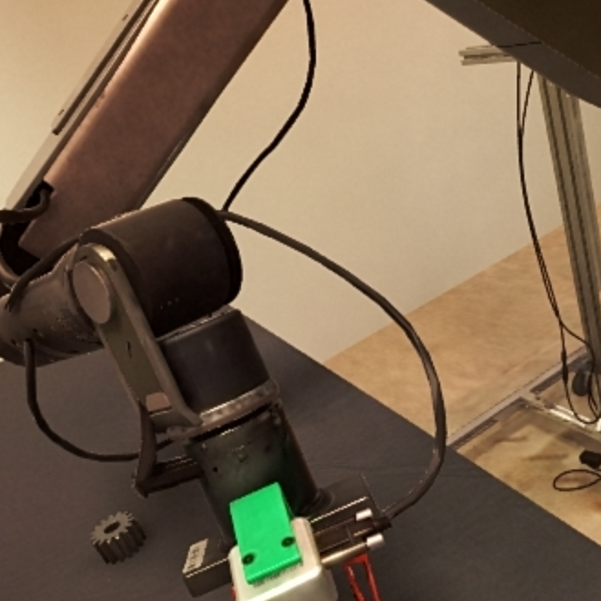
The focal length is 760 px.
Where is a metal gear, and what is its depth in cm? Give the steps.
Location: (115, 539)
Edge pixels: (97, 551), (140, 524)
Apparent span = sqrt((140 - 97)**2 + (551 - 524)**2) = 51 px
Physical span ~ 4.3 cm
Distance = focal length * physical span / apparent span = 760 * 4.3 / 51 = 64.1 cm
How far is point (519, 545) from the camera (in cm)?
54.1
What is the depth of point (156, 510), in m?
0.732
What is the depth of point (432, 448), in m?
0.672
